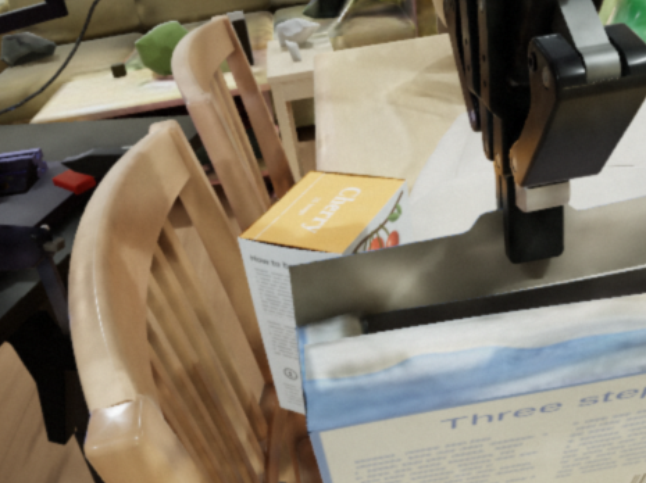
Question: At what distance from the camera does the chair located at (241, 186) appear, in inches? Just the number.
Answer: 31.5

Question: Depth ordering question: the spot at pixel (306, 68) in front of the spot at pixel (616, 131) relative to the camera?
Answer: No

Question: the depth at the spot at pixel (624, 471), in inches? Just the number.
Answer: 12.8

